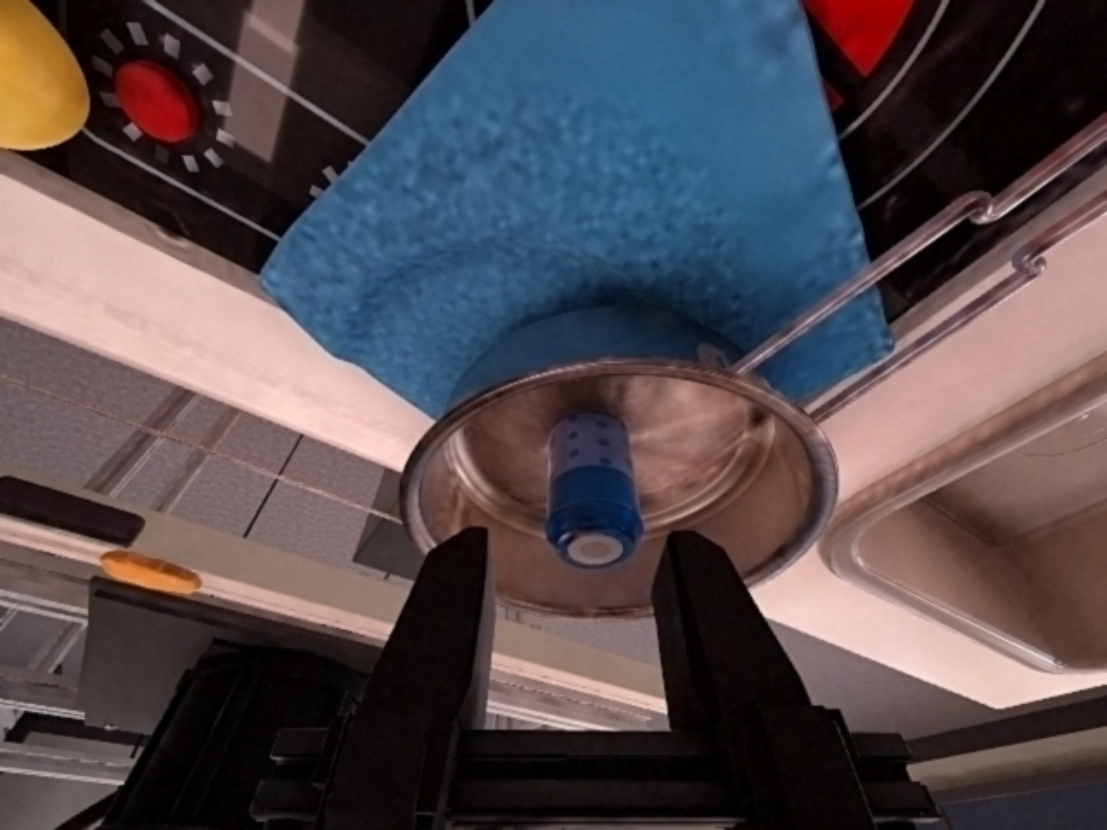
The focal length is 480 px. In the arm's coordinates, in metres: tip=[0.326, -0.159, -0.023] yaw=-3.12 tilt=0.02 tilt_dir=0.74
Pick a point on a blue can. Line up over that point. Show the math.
Blue can: at (599, 462)
Spot straight below the gripper: (572, 443)
Offset right in the image ~ 0.005 m
Offset up in the image ~ 0.013 m, after correcting for the viewing angle (in raw pixels, the point is below the landing spot)
Image right, in the arm's axes = (cos(yaw), sin(yaw)) = (cos(-3.12), sin(-3.12)) = (-1.000, -0.022)
Image up, in the arm's axes = (-sin(yaw), cos(yaw)) = (0.022, -1.000)
Move = offset right * image right + offset up * image up = 0.005 * (-1.000, -0.022) + 0.013 * (0.022, -1.000) = (-0.005, -0.013) m
Target = tip + move = (0.326, -0.159) + (-0.005, -0.013) = (0.321, -0.172) m
Distance to move = sqrt((-0.005)**2 + (-0.013)**2) = 0.014 m
Lined up before the move (within 0.02 m)? 0.014 < 0.02, so yes
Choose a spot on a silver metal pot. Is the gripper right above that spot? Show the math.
Silver metal pot: at (670, 400)
Spot straight below the gripper: (572, 443)
Offset right in the image ~ 0.024 m
Offset up in the image ~ 0.015 m
Image right, in the arm's axes = (cos(yaw), sin(yaw)) = (cos(-3.12), sin(-3.12)) = (-1.000, -0.022)
Image up, in the arm's axes = (-sin(yaw), cos(yaw)) = (0.022, -1.000)
Move = offset right * image right + offset up * image up = 0.024 * (-1.000, -0.022) + 0.015 * (0.022, -1.000) = (-0.024, -0.016) m
Target = tip + move = (0.326, -0.159) + (-0.024, -0.016) = (0.302, -0.175) m
Distance to move = sqrt((-0.024)**2 + (-0.016)**2) = 0.029 m
Lined up (within 0.02 m)? 0.029 >= 0.02, so no
